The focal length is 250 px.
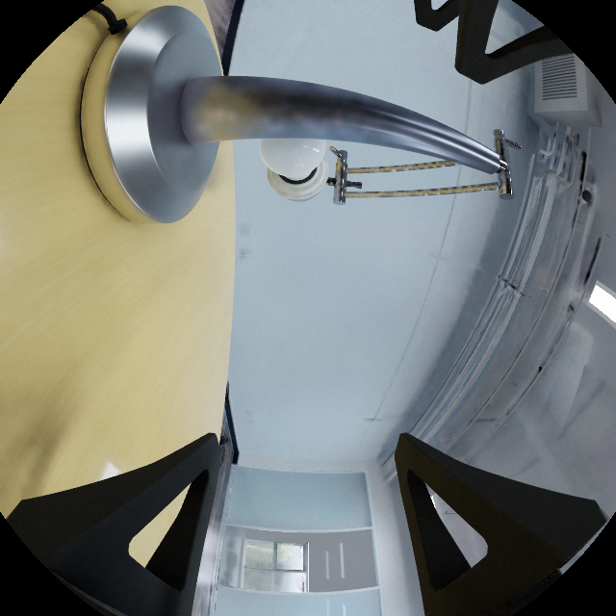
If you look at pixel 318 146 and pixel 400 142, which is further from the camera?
pixel 318 146

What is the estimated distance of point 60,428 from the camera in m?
0.07

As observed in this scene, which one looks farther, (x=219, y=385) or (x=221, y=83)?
(x=219, y=385)

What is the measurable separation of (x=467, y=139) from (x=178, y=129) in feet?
0.58

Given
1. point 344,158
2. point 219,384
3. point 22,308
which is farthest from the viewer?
point 219,384

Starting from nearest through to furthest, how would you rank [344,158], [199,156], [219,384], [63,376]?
[63,376] → [199,156] → [344,158] → [219,384]

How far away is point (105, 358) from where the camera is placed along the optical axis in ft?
0.36

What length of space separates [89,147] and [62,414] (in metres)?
0.12

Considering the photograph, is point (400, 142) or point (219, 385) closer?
point (400, 142)

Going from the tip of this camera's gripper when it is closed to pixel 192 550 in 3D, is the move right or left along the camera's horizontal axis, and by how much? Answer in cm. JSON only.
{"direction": "left", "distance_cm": 3.7}

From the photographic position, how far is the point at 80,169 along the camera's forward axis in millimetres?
69

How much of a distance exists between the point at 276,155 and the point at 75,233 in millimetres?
128

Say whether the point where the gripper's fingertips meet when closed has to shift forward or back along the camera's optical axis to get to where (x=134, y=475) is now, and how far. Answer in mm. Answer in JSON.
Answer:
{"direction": "back", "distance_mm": 44}

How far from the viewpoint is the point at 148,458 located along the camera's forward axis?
0.15m

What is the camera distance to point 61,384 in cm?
7.3

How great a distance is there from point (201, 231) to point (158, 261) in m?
0.09

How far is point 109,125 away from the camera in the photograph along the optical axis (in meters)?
0.06

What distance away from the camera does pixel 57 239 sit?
6.7cm

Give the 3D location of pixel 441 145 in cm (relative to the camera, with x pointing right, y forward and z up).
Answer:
(8.2, 11.9, 10.0)

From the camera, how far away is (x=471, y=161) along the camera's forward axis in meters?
0.12

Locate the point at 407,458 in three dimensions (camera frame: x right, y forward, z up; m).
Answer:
(0.035, 0.075, -0.053)

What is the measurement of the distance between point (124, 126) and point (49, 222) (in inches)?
2.01

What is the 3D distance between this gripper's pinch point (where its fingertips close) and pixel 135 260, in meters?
0.15

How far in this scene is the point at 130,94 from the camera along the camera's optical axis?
0.201ft

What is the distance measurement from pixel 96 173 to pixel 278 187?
0.16m

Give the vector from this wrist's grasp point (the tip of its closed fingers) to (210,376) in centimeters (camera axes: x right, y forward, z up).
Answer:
(-13.4, 23.6, -4.0)

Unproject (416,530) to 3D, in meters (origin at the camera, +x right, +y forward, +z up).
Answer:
(0.036, 0.057, -0.075)
